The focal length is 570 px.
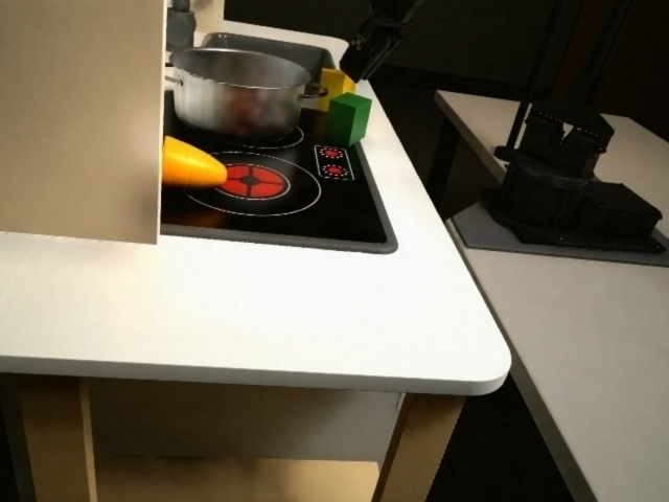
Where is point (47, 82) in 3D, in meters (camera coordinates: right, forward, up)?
(-0.143, 0.284, 0.084)

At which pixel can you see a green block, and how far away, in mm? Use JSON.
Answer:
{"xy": [345, 118], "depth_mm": 511}

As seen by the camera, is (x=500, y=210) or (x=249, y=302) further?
(x=500, y=210)

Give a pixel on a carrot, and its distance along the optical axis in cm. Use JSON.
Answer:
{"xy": [199, 176], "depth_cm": 37.9}

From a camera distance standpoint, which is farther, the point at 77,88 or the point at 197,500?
the point at 197,500

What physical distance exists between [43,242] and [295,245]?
0.478ft

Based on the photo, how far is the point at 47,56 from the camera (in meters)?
0.278

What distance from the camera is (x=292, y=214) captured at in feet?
1.286

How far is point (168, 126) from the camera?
1.616ft

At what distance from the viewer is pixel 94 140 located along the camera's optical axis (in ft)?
0.990

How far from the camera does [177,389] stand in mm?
401

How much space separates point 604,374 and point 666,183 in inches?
24.91

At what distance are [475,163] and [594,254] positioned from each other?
1.532 meters

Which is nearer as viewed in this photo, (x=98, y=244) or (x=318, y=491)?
(x=98, y=244)

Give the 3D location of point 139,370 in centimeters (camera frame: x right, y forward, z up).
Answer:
(-8.8, 25.9, -5.4)

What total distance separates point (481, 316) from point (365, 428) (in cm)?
15.9

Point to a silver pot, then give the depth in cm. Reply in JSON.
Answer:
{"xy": [269, 110], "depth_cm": 46.9}

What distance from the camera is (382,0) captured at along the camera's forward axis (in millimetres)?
473

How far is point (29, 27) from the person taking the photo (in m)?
0.270

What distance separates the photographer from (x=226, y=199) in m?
0.396
